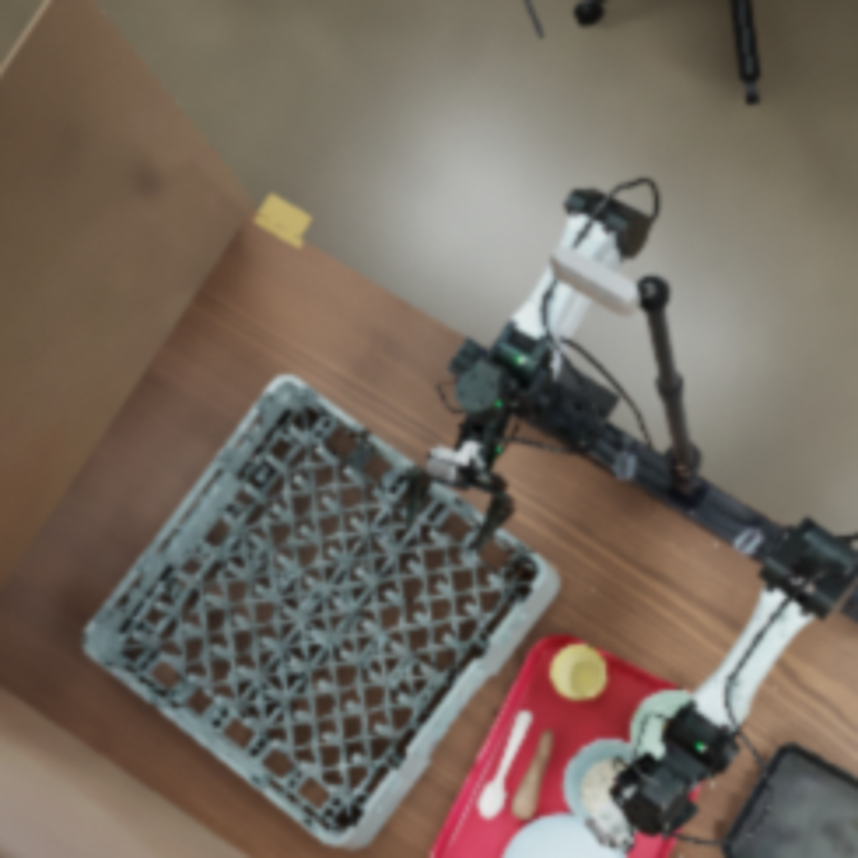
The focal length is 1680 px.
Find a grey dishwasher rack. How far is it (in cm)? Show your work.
Position in the image: (201, 520)
Edge pixels: (179, 509), (455, 716)
Apparent size = √((455 - 179)² + (716 - 509)²) = 345 px
Physical size ≈ 51.4 cm
Distance from the camera = focal length × physical size / apparent size = 1680 × 51.4 / 345 = 250.3 cm
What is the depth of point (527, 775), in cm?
234.0
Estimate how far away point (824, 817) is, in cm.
230.6
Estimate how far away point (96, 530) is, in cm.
250.6
